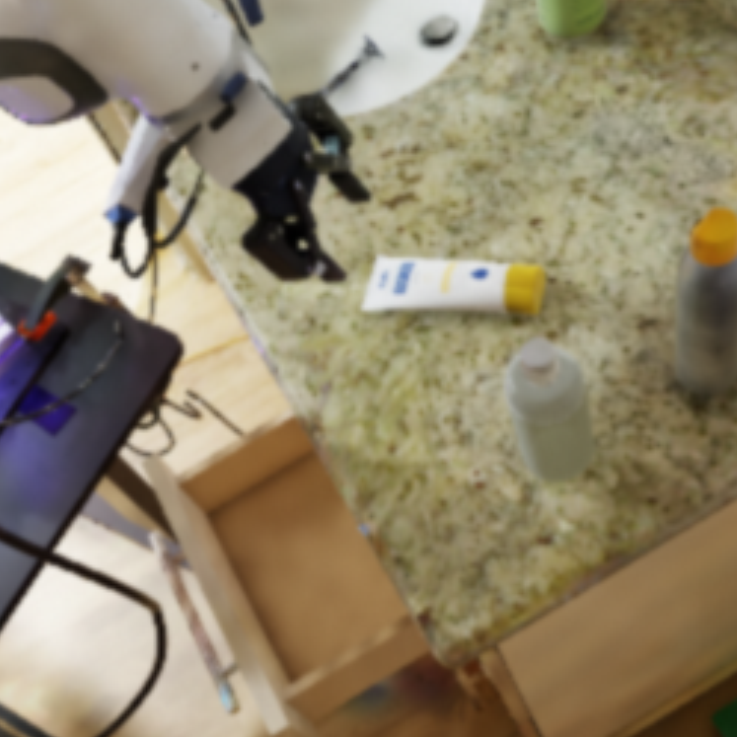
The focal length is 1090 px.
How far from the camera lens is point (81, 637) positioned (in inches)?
72.31

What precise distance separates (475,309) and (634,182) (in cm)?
19.3

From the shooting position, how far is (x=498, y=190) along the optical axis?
1041mm

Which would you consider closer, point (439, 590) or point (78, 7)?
point (78, 7)

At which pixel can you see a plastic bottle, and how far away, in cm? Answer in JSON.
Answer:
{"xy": [566, 442], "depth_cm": 81.8}

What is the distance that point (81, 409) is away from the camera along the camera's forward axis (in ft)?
3.863

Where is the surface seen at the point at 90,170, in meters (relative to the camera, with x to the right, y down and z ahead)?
(-0.607, -0.431, 2.394)

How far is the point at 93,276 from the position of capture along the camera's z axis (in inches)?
88.12

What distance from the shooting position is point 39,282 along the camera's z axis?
1.284m

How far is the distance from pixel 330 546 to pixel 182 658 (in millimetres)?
827

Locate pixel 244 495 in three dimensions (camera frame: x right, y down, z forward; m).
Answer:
(-0.127, 0.130, 1.105)

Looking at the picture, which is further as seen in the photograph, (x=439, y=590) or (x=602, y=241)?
(x=602, y=241)

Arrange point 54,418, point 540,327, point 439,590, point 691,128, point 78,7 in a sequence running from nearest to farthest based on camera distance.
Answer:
1. point 78,7
2. point 439,590
3. point 540,327
4. point 691,128
5. point 54,418

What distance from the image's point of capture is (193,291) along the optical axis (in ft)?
7.069

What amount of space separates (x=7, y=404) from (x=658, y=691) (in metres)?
0.894

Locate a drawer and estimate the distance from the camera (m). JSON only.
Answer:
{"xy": [303, 560], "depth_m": 1.054}

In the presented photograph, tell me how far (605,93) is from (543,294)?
23.3 centimetres

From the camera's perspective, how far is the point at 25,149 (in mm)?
2478

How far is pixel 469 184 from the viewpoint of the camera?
41.46 inches
